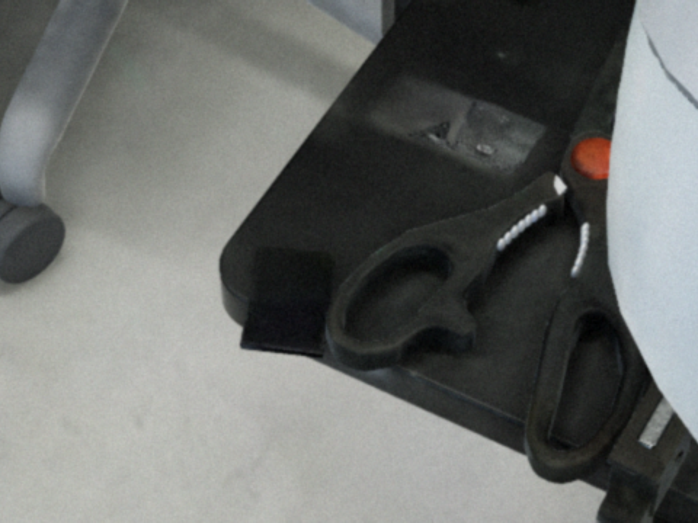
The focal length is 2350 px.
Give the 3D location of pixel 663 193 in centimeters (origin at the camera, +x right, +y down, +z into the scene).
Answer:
(5.0, -1.1, 37.5)

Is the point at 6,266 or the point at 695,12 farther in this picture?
the point at 6,266

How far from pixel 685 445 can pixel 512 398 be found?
67mm

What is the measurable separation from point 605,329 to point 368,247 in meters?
0.082

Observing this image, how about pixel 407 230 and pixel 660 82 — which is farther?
pixel 407 230

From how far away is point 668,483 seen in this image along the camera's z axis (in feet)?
2.199

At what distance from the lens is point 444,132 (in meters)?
0.784

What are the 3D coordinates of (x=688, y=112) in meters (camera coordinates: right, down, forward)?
(0.053, -0.023, 0.365)

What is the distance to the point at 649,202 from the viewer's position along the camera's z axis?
0.380m

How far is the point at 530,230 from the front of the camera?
75.9cm

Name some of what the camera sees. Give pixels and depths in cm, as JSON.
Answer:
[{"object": "black scissors", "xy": [599, 307], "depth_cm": 72.5}, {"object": "office chair", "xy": [74, 32], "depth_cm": 161.0}]

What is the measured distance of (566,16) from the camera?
819mm

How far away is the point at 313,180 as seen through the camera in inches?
30.43

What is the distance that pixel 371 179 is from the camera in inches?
30.43

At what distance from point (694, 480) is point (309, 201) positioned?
0.522 ft

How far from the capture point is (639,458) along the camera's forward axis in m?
0.650

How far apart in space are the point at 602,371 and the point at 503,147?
95mm

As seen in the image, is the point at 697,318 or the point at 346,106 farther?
the point at 346,106
